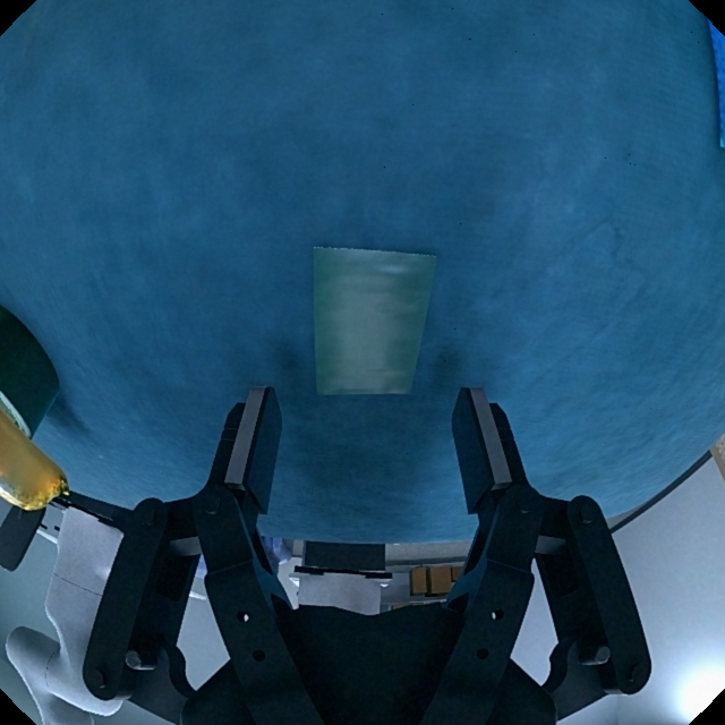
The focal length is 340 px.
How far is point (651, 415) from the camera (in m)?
0.189
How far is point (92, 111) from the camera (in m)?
0.069
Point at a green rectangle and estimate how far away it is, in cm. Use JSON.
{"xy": [377, 358], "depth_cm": 15.1}
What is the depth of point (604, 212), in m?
0.098
